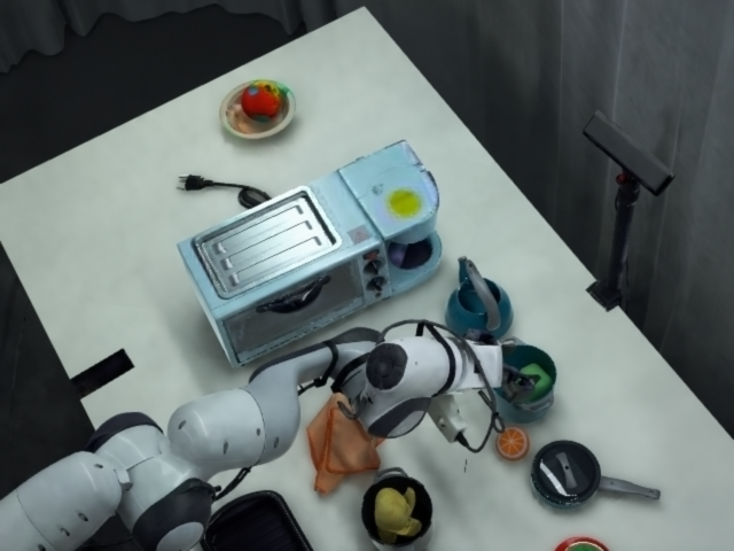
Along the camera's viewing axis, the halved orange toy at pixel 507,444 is 2.0 m out.
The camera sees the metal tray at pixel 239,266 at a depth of 2.1 m.
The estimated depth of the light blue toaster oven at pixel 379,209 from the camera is 2.1 m.
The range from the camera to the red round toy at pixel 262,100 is 2.5 m.
